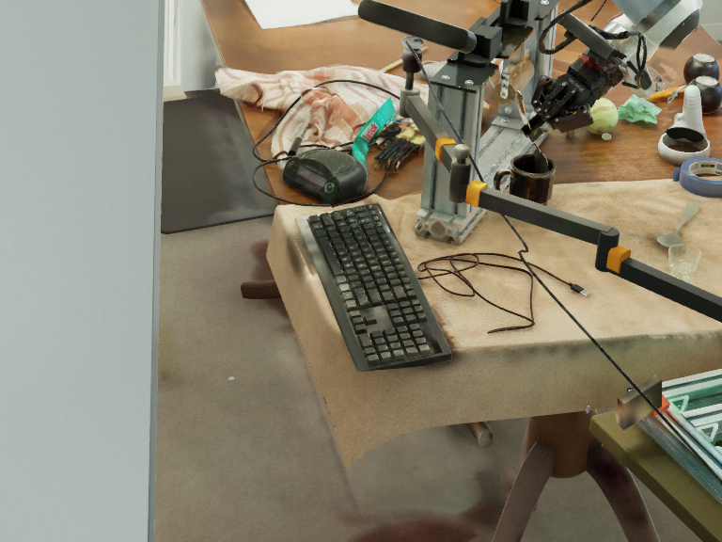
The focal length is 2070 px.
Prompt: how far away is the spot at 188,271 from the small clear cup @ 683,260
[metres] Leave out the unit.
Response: 1.75

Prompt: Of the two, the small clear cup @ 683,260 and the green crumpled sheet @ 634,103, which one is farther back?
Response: green crumpled sheet

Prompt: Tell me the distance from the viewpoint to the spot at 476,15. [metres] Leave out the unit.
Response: 4.18

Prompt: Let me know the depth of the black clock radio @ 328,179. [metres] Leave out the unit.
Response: 3.45

